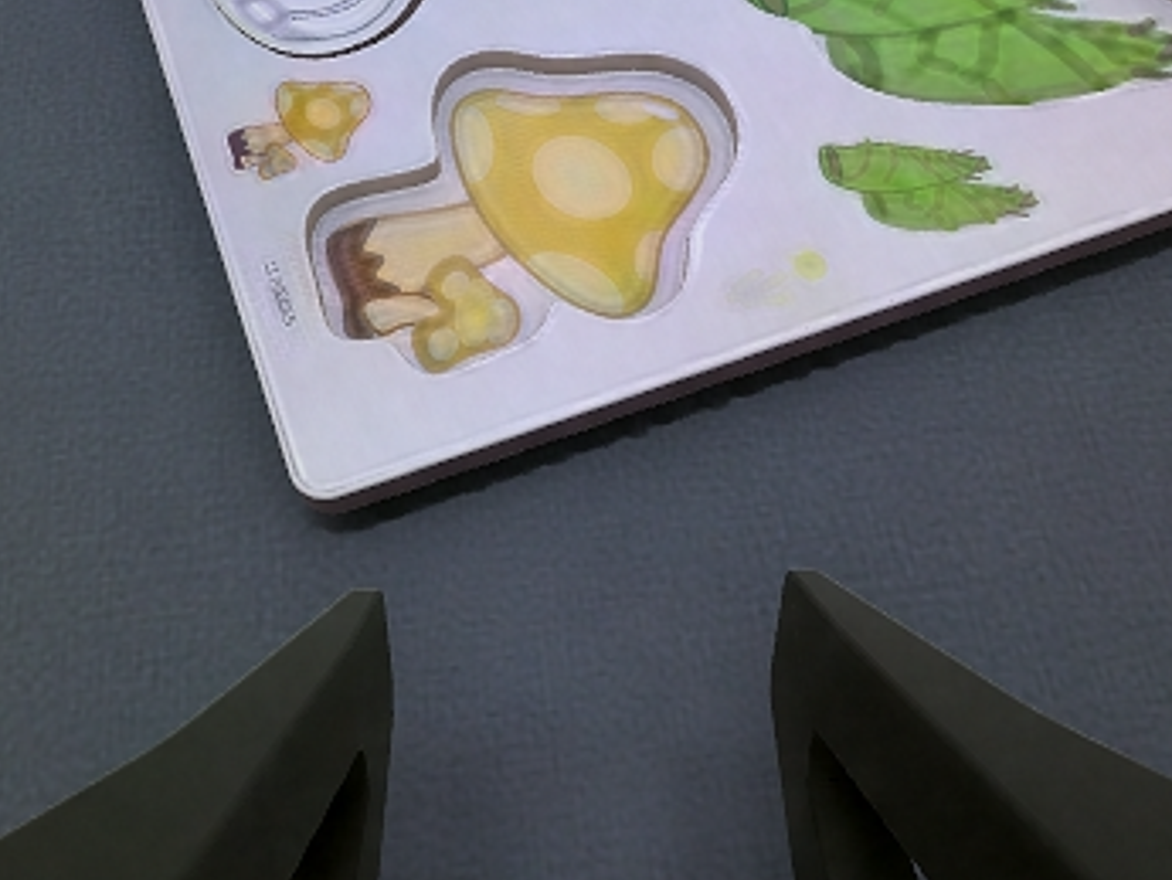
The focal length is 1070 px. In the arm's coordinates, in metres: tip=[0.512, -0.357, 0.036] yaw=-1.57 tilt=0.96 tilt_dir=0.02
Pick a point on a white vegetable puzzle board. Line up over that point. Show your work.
White vegetable puzzle board: pixel (939, 73)
Spot straight below the gripper: (578, 719)
Gap right in the picture ≈ 0.057 m
Gap up in the picture ≈ 0.099 m
Picture right, in the arm's axes = (cos(yaw), sin(yaw)) = (cos(-1.57), sin(-1.57)) = (0.001, -1.000)
Picture up, in the arm's axes = (-sin(yaw), cos(yaw)) = (1.000, 0.001)
Move = gap right · picture right + gap up · picture up = 0.057 · (0.001, -1.000) + 0.099 · (1.000, 0.001) = (0.099, -0.057) m
New position = tip + move = (0.512, -0.357) + (0.099, -0.057) = (0.611, -0.414) m
Length of the move = √(0.099² + (-0.057)²) = 0.114 m
Lined up before moving (within 0.02 m)? 0.114 ≥ 0.02, so no
